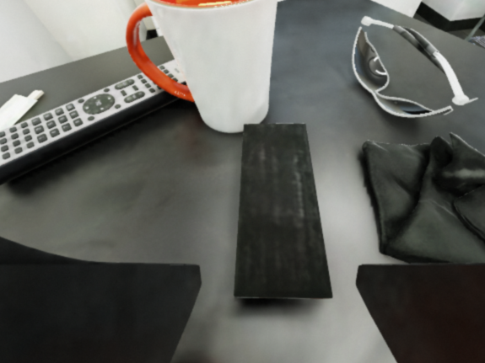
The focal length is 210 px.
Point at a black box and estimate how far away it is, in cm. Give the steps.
Position in the image: (274, 200)
Edge pixels: (283, 122), (283, 297)
Size in pixels = 297 - 122 = 175 px
Actual size ≈ 12.5 cm
Depth = focal length × actual size / size in pixels = 210 × 12.5 / 175 = 15.0 cm
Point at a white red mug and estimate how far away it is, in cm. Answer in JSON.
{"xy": [222, 69], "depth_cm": 14.8}
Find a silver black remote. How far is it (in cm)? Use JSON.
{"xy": [34, 136], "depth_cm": 18.5}
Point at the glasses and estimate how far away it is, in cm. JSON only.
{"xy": [369, 67], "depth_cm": 25.7}
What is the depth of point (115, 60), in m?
0.29
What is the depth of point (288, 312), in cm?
13.1
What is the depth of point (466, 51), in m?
0.29
